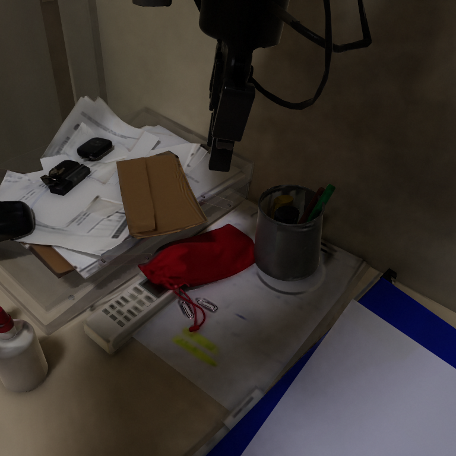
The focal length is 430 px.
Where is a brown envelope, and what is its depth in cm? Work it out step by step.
Location: (164, 193)
Endpoints: (122, 202), (190, 187)
Size in pixels = sqrt((190 - 122)^2 + (202 - 187)^2) = 70 px
True size ≈ 9.5 cm
Distance = focal length * true size / size in pixels = 430 * 9.5 / 70 = 58.4 cm
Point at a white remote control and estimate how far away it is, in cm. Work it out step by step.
Location: (118, 325)
Endpoints: (93, 340), (159, 285)
Size in pixels = sqrt((159 - 93)^2 + (340 - 285)^2) = 86 px
True size ≈ 9.6 cm
Distance = focal length * true size / size in pixels = 430 * 9.6 / 86 = 48.0 cm
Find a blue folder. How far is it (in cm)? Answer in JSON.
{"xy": [440, 344], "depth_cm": 47.5}
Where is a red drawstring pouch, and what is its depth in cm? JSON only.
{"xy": [177, 262], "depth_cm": 52.1}
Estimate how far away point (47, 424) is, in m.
0.408
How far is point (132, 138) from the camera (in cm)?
72.8
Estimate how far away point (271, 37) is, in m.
0.366
